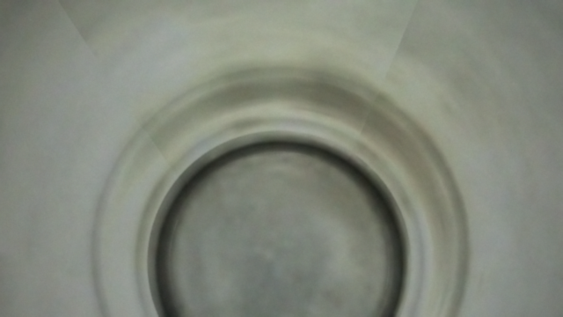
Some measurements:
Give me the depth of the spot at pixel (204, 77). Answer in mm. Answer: about 107 millimetres
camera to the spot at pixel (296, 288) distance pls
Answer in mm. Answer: about 118 millimetres
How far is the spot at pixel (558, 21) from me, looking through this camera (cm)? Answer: about 6.2 centimetres
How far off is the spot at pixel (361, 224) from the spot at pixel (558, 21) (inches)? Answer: about 2.9 inches
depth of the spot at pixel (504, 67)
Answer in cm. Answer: about 7.4 centimetres
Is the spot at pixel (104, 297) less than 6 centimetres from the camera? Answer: no
